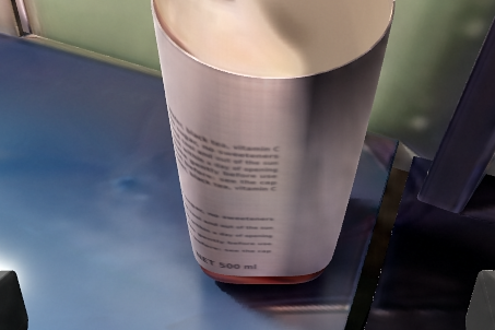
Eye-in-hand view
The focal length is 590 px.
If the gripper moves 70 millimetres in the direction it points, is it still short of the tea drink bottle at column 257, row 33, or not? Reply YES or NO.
NO
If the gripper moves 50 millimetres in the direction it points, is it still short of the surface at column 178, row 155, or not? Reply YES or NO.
YES
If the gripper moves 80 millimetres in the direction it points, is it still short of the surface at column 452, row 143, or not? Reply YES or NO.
YES
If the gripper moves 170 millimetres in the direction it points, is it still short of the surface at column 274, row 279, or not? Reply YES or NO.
NO
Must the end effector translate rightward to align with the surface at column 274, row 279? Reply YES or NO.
YES
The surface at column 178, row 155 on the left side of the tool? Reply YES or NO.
YES
